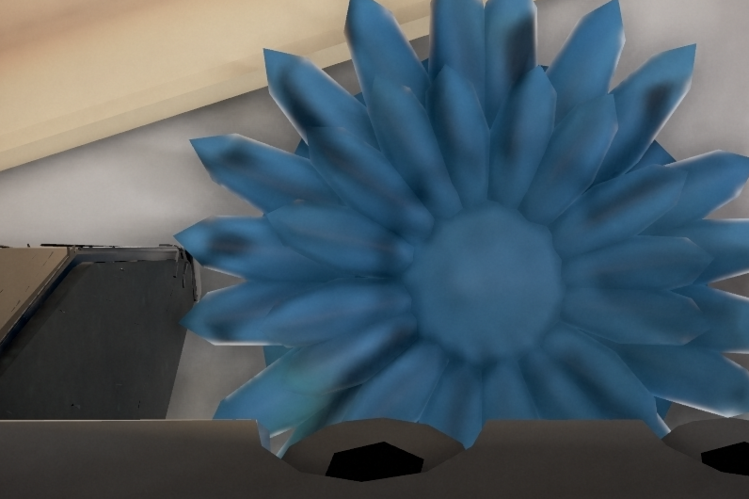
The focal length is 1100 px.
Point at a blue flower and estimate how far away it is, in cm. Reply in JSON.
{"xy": [453, 216], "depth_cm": 10.1}
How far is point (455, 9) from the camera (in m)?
0.102
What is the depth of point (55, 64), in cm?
10.9
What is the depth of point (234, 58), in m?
0.110
